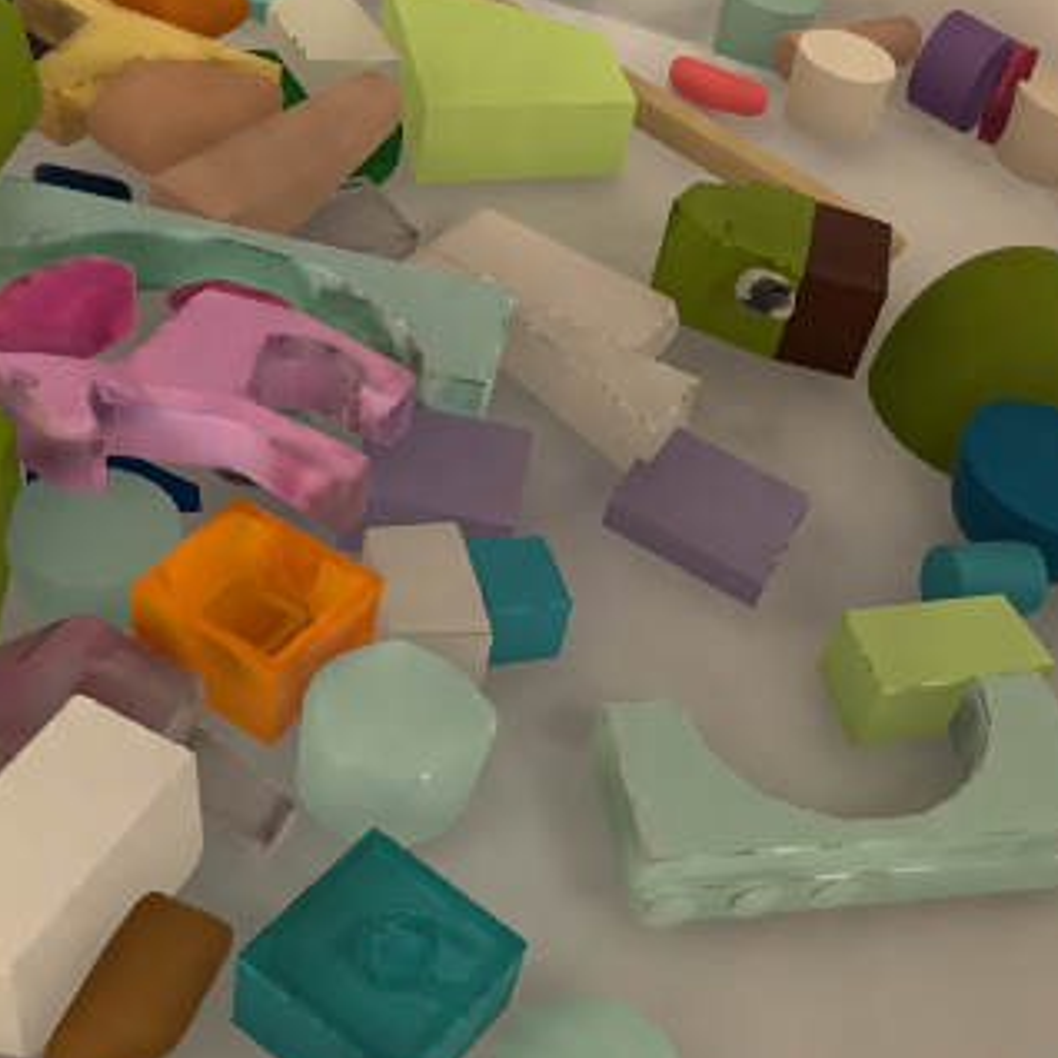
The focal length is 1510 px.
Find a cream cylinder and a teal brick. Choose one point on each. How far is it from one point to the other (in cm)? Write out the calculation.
Cream cylinder: pixel (823, 68), depth: about 22.6 cm
Teal brick: pixel (414, 959), depth: about 11.4 cm
Offset across the image: about 12.1 cm
Depth offset = 22.6 - 11.4 = 11.2 cm
Straight-line distance = sqrt(offset across the image^2 + depth offset^2) = sqrt(12.1^2 + 11.2^2) = 16.5 cm
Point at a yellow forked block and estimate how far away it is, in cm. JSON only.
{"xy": [98, 31], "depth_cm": 18.4}
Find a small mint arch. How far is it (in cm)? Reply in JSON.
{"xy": [1009, 776], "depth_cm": 14.4}
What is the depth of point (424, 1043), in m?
0.110
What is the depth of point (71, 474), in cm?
14.1
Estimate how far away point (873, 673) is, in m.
0.149
